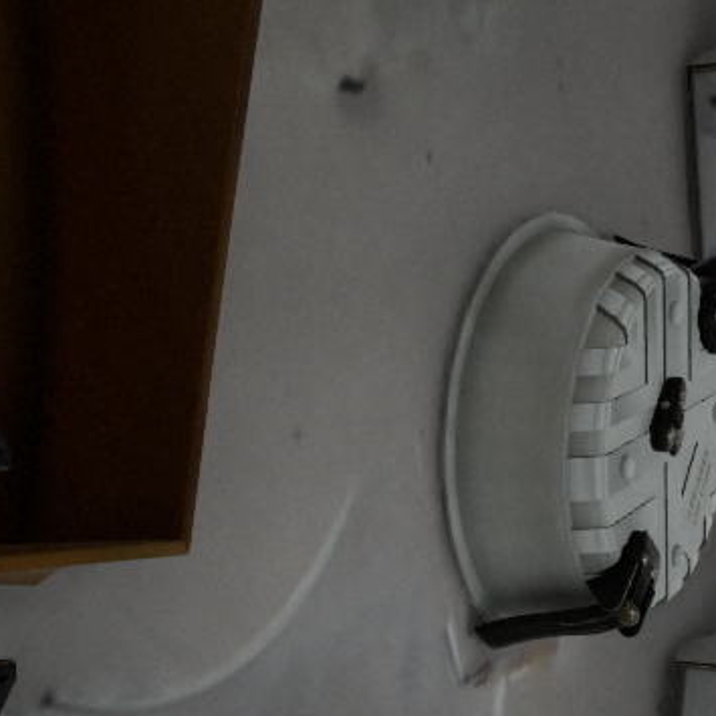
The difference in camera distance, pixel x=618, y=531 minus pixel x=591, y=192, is -9.1 centimetres.
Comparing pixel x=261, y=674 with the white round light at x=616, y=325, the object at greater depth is the white round light at x=616, y=325.
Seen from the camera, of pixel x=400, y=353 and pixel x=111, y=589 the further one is pixel x=400, y=353.
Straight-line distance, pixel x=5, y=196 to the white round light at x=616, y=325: 21.4 centimetres.
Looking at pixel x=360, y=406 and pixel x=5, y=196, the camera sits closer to pixel x=5, y=196.
